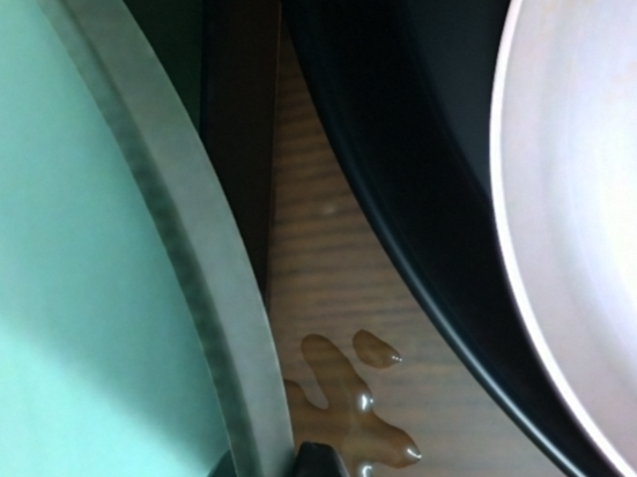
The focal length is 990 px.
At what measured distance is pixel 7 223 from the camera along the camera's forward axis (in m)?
0.104

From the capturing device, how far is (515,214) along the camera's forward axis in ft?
0.643

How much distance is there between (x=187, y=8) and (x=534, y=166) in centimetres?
8.9

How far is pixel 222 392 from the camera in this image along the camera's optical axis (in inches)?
2.93

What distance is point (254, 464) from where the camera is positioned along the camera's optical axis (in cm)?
7.6

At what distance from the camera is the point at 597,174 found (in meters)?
0.204

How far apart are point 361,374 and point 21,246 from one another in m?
0.154

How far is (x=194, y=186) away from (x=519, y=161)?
0.127 meters

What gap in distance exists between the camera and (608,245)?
207mm

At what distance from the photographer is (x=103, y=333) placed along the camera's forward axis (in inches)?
4.07

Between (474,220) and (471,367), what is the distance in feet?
0.106

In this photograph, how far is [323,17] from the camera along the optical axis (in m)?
0.201

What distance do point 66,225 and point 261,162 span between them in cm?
13.0

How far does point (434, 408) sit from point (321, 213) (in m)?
0.055

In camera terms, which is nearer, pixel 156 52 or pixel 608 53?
pixel 608 53

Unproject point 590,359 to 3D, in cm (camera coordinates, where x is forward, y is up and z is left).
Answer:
(20.4, -2.4, -5.5)

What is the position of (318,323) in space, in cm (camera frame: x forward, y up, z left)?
(25.0, -2.2, 0.0)

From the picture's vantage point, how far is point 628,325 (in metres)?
0.209

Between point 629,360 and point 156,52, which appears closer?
point 629,360

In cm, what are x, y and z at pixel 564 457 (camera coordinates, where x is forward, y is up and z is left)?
(20.2, -4.4, -4.9)
